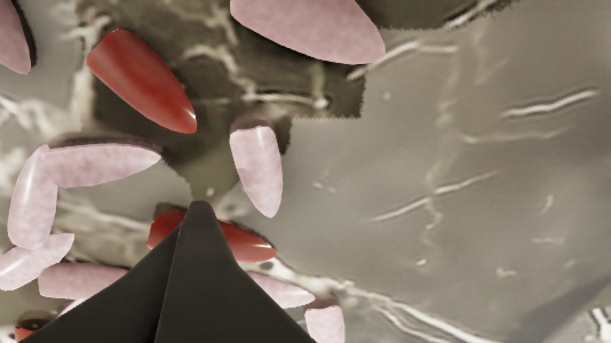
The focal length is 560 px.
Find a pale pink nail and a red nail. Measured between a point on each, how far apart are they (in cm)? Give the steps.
Pale pink nail: pixel (250, 143), depth ≈ 9.7 cm
Red nail: pixel (165, 106), depth ≈ 9.4 cm
Offset across the image ≈ 1.5 cm
Depth offset = 9.7 − 9.4 = 0.3 cm
Straight-line distance = √(offset across the image² + depth offset²) = √(1.5² + 0.3²) = 1.5 cm
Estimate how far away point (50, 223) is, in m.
0.111
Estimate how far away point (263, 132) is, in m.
0.097
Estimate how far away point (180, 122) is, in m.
0.096
